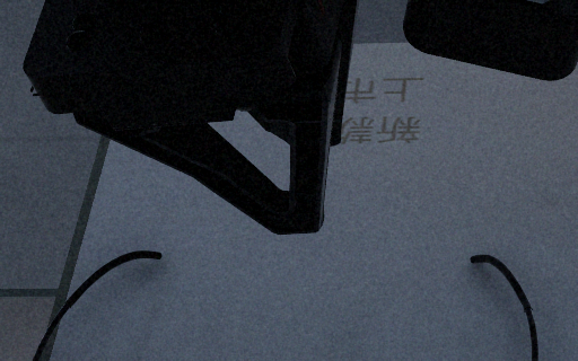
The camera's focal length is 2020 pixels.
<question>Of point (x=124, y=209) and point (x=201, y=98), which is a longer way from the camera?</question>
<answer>Point (x=124, y=209).</answer>
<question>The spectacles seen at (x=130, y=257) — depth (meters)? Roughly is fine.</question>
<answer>0.67 meters.</answer>
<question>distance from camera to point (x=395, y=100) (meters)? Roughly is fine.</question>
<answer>0.74 meters.</answer>
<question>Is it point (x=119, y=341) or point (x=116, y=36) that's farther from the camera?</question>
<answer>Point (x=119, y=341).</answer>
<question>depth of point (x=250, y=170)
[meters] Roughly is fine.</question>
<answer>0.54 meters.</answer>
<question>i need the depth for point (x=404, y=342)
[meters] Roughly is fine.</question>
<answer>0.64 meters.</answer>
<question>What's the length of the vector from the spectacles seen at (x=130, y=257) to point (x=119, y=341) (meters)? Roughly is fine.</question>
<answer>0.03 meters.</answer>
